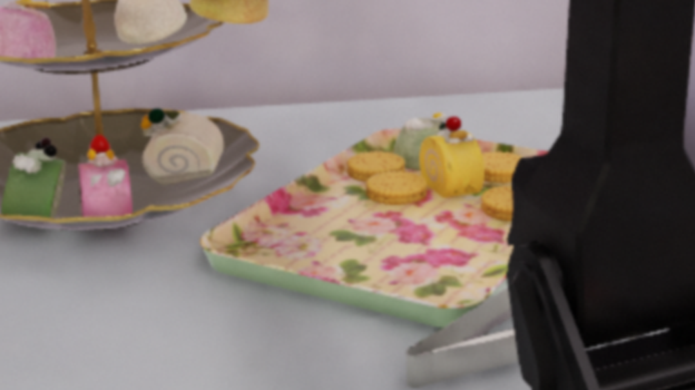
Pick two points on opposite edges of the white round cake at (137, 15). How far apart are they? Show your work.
Physical size ~ 5.4 cm
Edge pixels: (114, 23), (179, 1)
Size in the image = sqrt((179 - 114)**2 + (23 - 1)**2) = 69 px
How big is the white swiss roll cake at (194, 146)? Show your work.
Physical size ~ 6.0 cm
Edge pixels: (147, 146), (223, 146)
Size in the image = 223 - 147 = 76 px
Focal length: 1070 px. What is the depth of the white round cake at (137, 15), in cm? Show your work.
Distance = focal length * physical size / size in the image = 1070 * 5.4 / 69 = 83.7 cm
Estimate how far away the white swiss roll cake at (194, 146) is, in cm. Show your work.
Distance = focal length * physical size / size in the image = 1070 * 6.0 / 76 = 84.5 cm
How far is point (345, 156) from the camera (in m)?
0.918
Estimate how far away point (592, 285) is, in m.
0.422
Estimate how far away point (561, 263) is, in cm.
43.1
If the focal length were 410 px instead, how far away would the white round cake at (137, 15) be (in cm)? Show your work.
Distance = focal length * physical size / size in the image = 410 * 5.4 / 69 = 32.1 cm
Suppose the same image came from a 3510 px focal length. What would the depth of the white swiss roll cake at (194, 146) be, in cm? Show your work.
Distance = focal length * physical size / size in the image = 3510 * 6.0 / 76 = 277.1 cm
